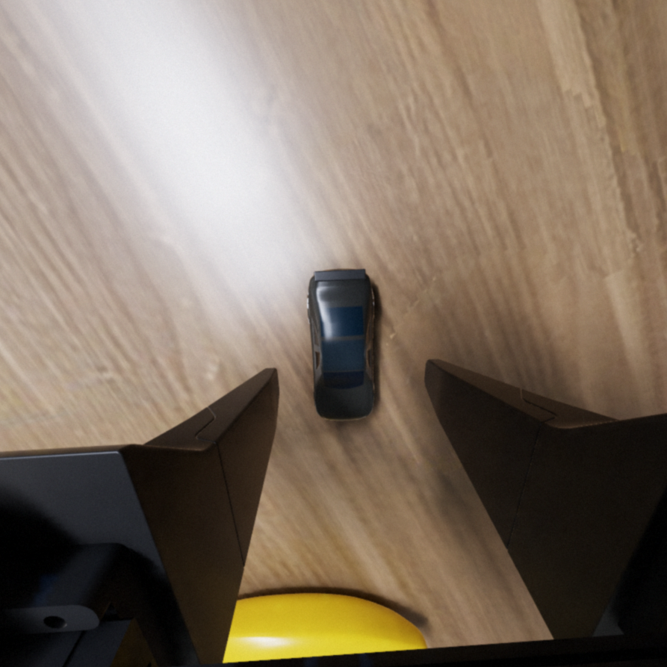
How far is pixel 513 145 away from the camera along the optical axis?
129 mm

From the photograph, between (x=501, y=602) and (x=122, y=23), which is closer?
(x=122, y=23)

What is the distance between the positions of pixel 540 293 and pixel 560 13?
0.348 feet

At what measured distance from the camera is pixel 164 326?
0.145m

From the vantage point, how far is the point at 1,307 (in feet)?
0.464

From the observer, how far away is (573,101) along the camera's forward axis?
4.94 inches

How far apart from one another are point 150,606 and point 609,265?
19.5cm

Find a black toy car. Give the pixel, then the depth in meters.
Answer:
(344,373), 0.131 meters

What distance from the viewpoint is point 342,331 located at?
4.92 inches

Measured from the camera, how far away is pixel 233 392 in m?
0.083

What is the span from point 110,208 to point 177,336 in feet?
0.205

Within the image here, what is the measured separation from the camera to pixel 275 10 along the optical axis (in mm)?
116

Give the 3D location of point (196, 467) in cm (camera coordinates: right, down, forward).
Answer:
(-2.3, 2.3, 5.0)

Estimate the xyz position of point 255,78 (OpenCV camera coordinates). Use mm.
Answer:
(-31, -102, 121)

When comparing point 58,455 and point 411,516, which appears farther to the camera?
point 411,516

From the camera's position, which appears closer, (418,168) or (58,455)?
(58,455)

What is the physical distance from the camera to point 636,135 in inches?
5.07

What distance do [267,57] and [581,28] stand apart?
12.1 centimetres
